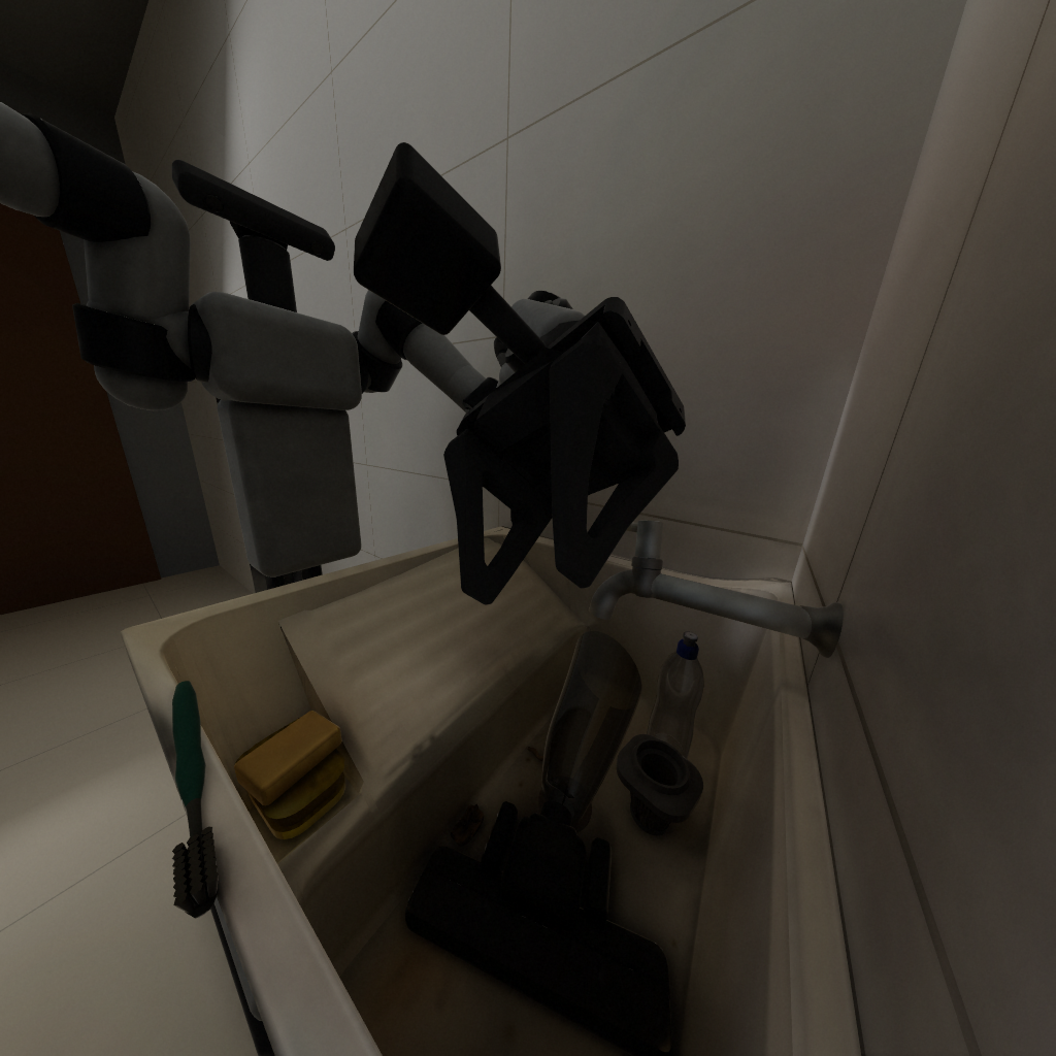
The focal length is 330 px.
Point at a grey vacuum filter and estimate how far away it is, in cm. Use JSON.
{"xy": [640, 763], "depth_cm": 40.5}
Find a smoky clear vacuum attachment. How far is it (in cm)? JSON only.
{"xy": [604, 692], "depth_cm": 48.8}
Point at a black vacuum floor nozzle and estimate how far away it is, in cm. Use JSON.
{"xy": [450, 908], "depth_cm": 31.6}
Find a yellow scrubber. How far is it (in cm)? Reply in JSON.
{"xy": [327, 784], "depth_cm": 29.6}
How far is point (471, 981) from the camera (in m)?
0.288
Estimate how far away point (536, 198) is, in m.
0.560
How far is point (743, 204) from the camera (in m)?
0.415
